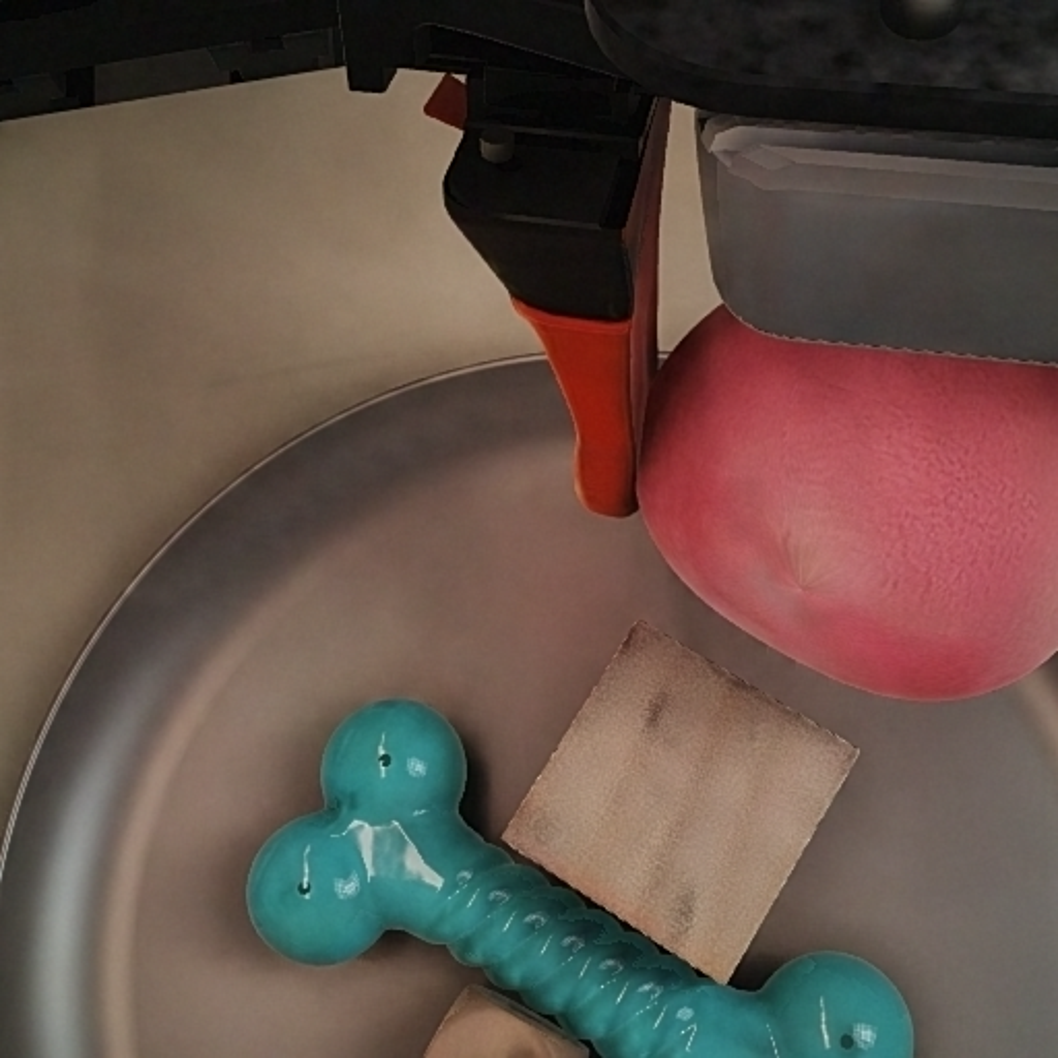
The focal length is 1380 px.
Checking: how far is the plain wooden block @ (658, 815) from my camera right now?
25.1 cm

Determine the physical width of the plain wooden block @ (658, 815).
4.8 cm

